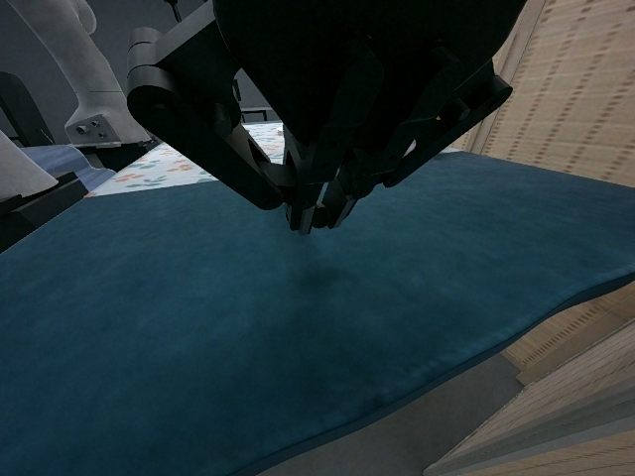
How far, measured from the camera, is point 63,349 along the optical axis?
0.113 m

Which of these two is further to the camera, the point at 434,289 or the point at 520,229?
the point at 520,229

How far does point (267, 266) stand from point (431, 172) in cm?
32.7

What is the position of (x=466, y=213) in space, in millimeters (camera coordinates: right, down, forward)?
(168, -27, 221)

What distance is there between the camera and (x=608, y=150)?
43.4cm

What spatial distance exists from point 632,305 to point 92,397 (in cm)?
92.3

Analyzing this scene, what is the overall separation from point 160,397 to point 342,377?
0.087 meters

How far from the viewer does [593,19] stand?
408 mm

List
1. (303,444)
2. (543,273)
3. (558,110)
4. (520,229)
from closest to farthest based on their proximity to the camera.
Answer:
(303,444)
(543,273)
(520,229)
(558,110)

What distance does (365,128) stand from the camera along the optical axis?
0.070 m

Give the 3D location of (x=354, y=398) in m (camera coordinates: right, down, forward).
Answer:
(0.017, 0.073, 0.090)

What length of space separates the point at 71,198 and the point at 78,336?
40.4 cm

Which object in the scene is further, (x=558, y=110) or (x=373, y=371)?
(x=558, y=110)

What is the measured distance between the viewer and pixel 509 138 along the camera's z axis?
0.575 meters

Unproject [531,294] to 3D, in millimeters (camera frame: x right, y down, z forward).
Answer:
(144, 38, 132)

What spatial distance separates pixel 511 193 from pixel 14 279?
52.0 centimetres

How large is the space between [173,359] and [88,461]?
3.8 cm

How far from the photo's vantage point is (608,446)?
25.7 centimetres

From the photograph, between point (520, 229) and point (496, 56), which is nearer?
point (520, 229)

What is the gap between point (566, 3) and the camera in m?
0.432

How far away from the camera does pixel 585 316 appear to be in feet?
1.756

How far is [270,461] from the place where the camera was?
0.084m

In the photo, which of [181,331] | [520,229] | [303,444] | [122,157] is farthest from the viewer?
[122,157]
